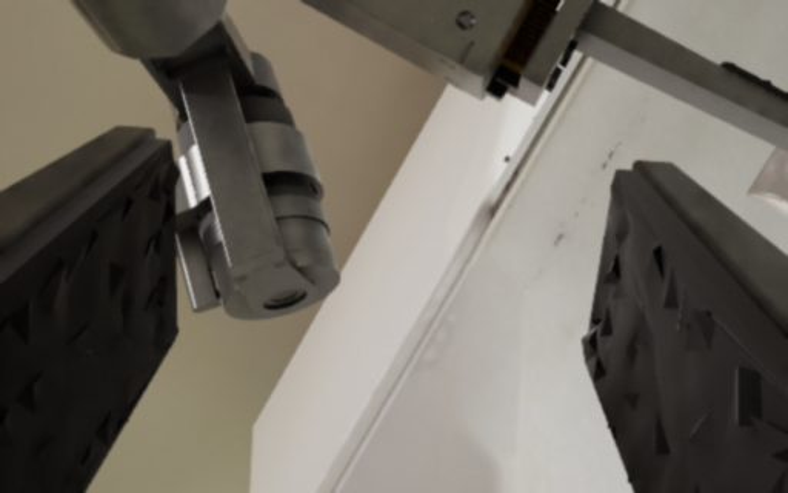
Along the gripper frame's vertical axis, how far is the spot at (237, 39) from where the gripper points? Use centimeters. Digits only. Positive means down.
2.6
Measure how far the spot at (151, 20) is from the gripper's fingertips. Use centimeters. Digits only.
33.3
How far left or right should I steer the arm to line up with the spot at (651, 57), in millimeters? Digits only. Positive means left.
-62
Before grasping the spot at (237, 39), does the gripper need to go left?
Yes
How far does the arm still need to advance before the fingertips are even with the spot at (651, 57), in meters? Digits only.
0.137
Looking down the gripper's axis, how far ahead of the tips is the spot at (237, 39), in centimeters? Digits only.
39.6
